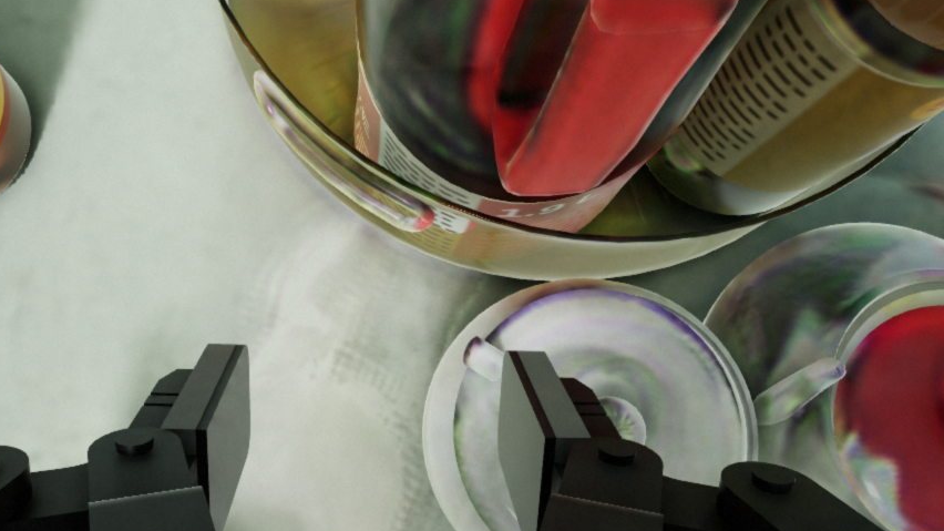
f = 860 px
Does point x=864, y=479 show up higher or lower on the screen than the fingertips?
Lower
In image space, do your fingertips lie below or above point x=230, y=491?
Above
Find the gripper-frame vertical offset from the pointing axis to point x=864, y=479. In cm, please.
Down by 6 cm
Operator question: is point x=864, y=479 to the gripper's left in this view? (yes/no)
No
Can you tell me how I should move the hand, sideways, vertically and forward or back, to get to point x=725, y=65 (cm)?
Right by 11 cm, up by 5 cm, forward by 14 cm
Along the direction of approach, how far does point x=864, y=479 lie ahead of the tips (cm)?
9 cm
